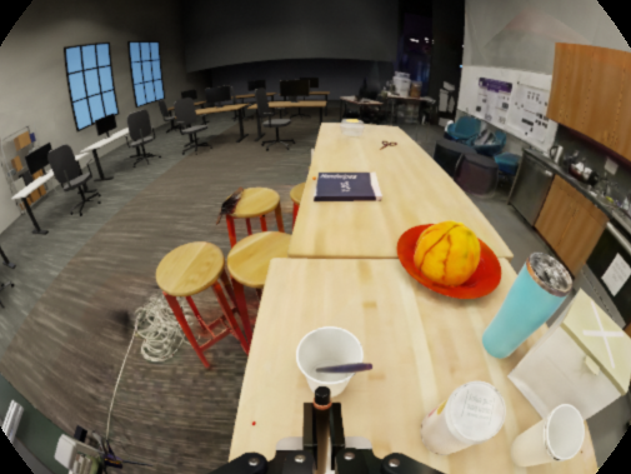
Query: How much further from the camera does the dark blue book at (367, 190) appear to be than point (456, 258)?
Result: about 37.5 cm
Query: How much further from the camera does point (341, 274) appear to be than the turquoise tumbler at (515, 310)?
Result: about 23.3 cm
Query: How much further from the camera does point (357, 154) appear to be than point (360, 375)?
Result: about 81.5 cm
